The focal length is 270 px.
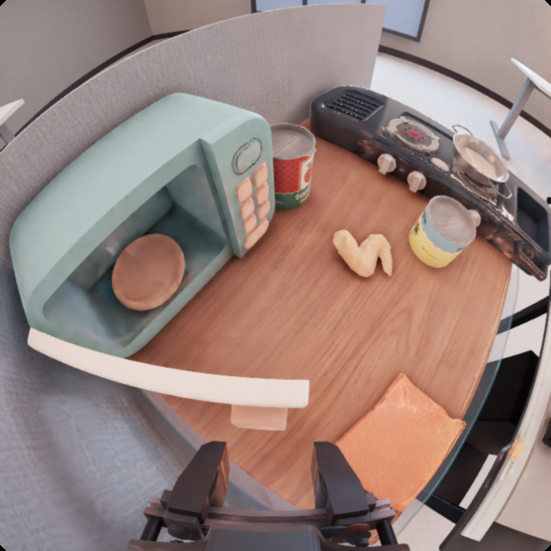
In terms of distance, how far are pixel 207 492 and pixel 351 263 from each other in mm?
235

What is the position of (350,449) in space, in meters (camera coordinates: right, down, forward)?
(0.067, 0.154, 0.194)

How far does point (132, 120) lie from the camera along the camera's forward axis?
0.555 feet

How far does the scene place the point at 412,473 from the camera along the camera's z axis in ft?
0.579

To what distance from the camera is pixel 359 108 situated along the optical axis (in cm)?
34.9

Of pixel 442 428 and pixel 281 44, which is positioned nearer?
pixel 442 428

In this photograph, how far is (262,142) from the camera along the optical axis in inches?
7.46

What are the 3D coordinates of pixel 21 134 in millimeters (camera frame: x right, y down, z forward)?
(-181, -100, 107)

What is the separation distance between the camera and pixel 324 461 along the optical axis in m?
0.096

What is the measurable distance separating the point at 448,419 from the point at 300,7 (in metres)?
0.505

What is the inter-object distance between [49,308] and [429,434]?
0.337 m

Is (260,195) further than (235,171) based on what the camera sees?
Yes

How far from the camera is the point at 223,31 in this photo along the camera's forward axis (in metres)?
0.182

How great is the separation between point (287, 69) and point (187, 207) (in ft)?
0.793

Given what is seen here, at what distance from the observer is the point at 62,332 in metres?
0.143

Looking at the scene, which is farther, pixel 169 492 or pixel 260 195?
pixel 260 195

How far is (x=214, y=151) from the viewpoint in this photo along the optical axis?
6.09 inches
